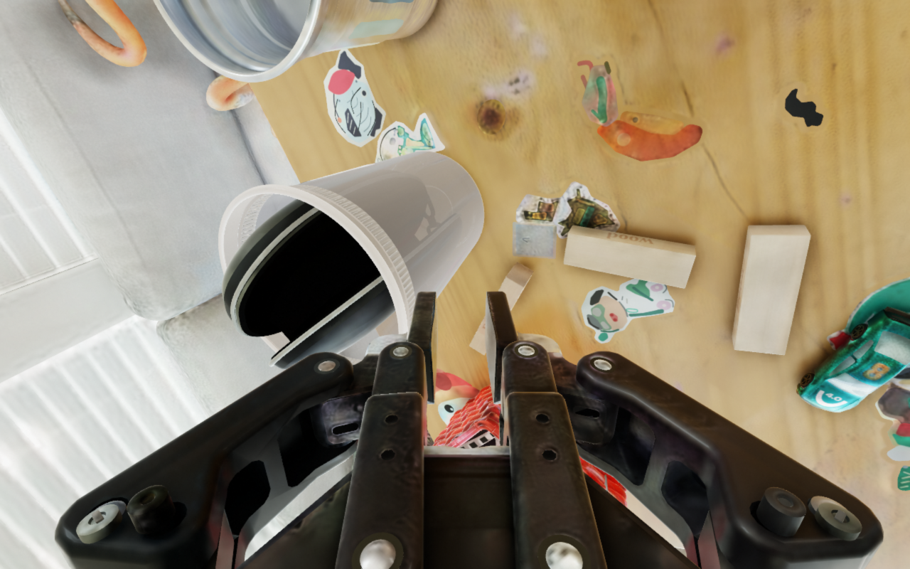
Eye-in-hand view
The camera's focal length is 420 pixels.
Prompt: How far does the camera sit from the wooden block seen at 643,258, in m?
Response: 0.256 m

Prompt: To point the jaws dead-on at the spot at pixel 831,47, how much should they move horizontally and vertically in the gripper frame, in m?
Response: Right by 0.167 m; up by 0.094 m

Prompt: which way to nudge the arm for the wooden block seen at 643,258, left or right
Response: Right

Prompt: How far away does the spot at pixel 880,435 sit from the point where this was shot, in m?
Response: 0.260 m

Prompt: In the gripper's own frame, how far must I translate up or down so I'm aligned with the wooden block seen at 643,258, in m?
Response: Down by 0.016 m

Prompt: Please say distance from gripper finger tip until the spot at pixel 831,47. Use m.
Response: 0.207 m

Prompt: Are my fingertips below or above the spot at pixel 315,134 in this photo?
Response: Below

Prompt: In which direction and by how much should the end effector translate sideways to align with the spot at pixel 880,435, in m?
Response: Right by 0.260 m

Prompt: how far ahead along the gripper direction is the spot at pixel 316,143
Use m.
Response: 0.219 m

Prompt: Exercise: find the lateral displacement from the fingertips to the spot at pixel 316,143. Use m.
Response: Left by 0.114 m

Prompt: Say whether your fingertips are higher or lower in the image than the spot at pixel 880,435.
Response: Higher

